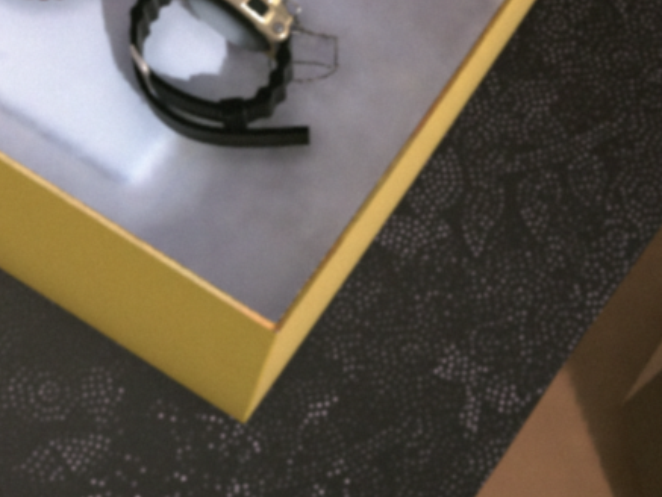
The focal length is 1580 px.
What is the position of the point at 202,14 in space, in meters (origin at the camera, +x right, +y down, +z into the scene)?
(-0.052, -0.095, 0.637)

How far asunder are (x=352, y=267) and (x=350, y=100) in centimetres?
7.4

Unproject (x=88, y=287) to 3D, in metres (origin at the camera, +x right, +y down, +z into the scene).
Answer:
(-0.089, 0.014, 0.579)

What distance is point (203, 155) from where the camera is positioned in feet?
2.12

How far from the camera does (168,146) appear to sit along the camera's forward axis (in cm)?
64.6

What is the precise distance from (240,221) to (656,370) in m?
0.45

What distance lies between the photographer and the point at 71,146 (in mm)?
640

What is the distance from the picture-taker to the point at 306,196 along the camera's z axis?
0.65 metres

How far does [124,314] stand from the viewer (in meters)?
0.58

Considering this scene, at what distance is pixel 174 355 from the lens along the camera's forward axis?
58.9 centimetres

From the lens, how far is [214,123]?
2.139 feet

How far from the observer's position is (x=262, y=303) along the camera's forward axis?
0.63 m

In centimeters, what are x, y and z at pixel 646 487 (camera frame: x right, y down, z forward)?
(20.4, 15.5, 104.1)

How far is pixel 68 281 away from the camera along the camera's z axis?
587 mm
